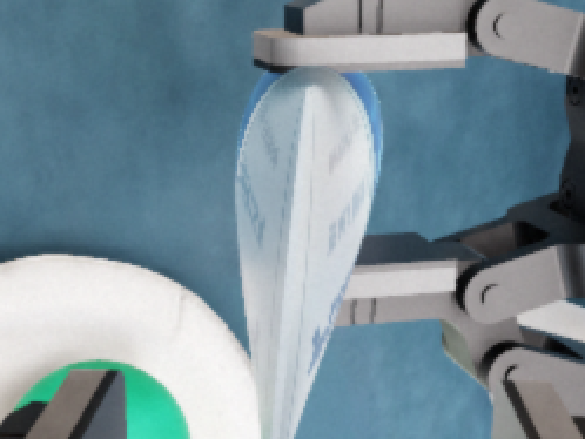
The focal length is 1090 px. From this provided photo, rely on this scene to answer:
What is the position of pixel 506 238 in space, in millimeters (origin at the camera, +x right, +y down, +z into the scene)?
(47, 4, 242)

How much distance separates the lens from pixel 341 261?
0.151 meters

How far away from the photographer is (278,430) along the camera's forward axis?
0.401 ft

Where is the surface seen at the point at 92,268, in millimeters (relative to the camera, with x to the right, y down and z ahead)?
(-68, 17, 372)

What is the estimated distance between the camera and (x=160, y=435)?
34.8 centimetres

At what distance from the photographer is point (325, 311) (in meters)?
0.142

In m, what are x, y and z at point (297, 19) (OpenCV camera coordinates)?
(0.001, -0.038, 0.207)

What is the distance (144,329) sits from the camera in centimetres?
39.3

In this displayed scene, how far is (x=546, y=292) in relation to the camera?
0.225 m

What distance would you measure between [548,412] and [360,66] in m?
0.087

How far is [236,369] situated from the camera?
0.417 meters

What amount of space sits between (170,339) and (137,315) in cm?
1.8

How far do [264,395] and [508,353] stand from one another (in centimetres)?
10.8

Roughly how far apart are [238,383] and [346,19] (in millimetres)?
238

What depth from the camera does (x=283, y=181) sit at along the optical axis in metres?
0.125

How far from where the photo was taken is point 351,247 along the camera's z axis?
0.525 feet
